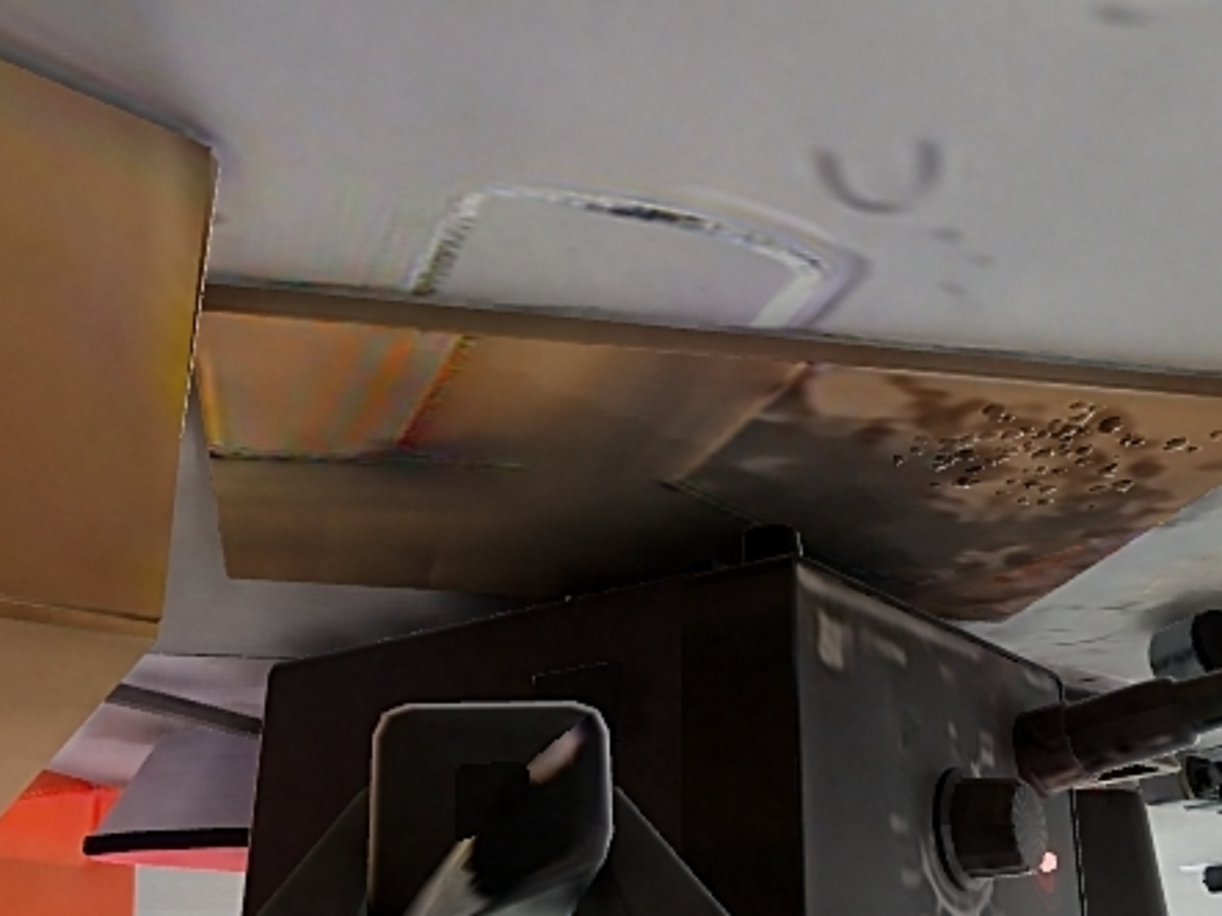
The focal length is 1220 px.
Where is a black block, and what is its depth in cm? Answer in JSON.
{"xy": [506, 848], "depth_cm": 8.8}
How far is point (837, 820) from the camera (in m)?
0.191
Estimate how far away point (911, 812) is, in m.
0.210
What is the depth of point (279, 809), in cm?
26.5
